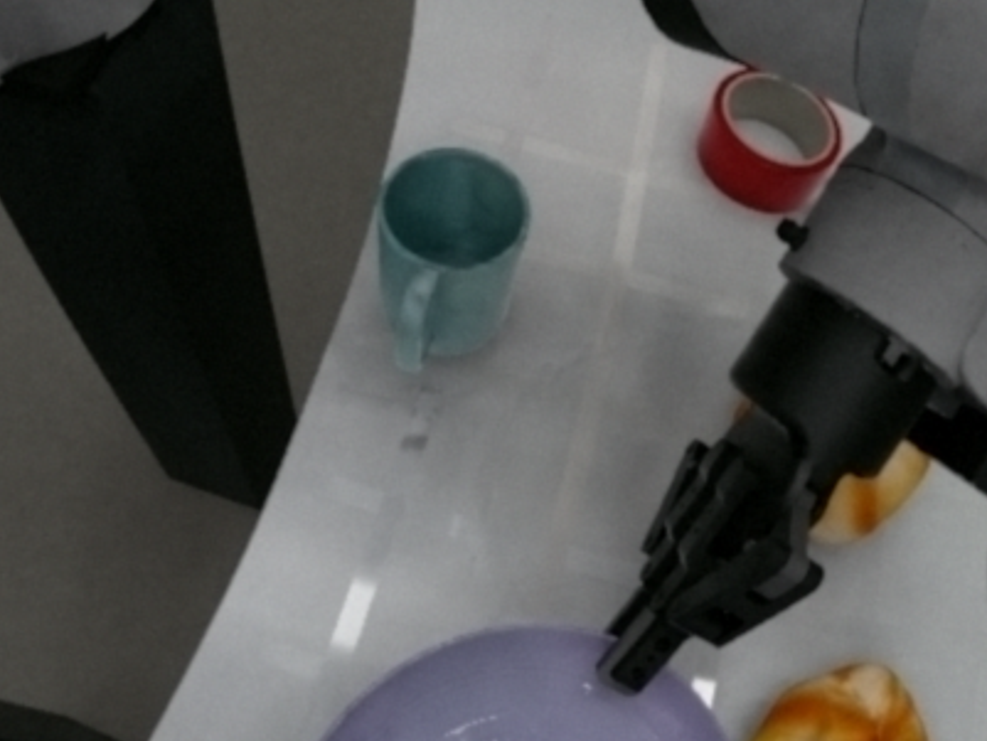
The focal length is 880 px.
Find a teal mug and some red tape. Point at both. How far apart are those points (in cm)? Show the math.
Teal mug: at (459, 227), depth ≈ 50.9 cm
Red tape: at (783, 107), depth ≈ 57.6 cm
Offset across the image ≈ 26.0 cm
Depth offset = 57.6 - 50.9 = 6.7 cm
Distance = √(offset across the image² + depth offset²) = √(26.0² + 6.7²) = 26.8 cm
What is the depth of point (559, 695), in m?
0.341
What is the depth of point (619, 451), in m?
0.470
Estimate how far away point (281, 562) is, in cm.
44.0
